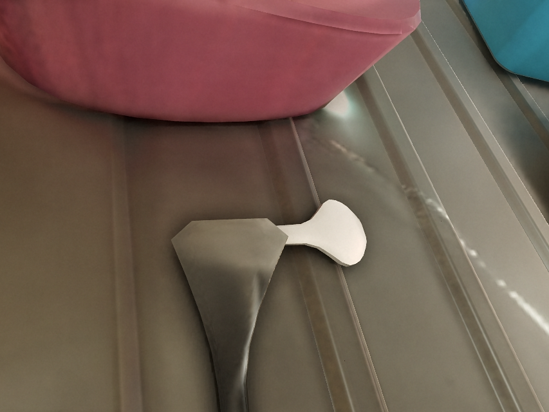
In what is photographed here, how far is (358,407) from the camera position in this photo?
103 millimetres

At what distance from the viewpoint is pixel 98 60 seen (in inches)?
4.46

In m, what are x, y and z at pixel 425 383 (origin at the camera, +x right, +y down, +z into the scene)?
(0.042, 0.050, 0.115)

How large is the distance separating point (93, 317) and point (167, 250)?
0.025 metres

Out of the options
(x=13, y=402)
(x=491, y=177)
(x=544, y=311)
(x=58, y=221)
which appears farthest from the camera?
(x=491, y=177)

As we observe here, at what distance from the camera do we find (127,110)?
0.415ft

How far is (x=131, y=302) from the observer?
102 mm

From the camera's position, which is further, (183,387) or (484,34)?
(484,34)

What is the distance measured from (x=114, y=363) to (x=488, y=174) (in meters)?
0.162

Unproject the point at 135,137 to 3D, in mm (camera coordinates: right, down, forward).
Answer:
(-42, -21, 130)

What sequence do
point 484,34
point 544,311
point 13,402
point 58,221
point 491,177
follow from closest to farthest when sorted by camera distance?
1. point 13,402
2. point 58,221
3. point 544,311
4. point 491,177
5. point 484,34

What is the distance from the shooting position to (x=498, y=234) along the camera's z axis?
16.0 cm

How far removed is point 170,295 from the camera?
4.21 inches

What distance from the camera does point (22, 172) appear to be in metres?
0.109

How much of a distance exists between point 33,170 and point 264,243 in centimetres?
6.3

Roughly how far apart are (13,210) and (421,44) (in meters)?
0.204

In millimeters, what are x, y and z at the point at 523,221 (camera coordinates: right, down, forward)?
(102, 6, 168)

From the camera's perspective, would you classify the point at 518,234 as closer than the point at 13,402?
No

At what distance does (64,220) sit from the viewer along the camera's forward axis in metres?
0.105

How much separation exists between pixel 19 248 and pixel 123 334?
0.031m

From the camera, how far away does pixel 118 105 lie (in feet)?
0.410

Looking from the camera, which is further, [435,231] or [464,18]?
[464,18]

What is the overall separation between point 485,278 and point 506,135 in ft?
0.303
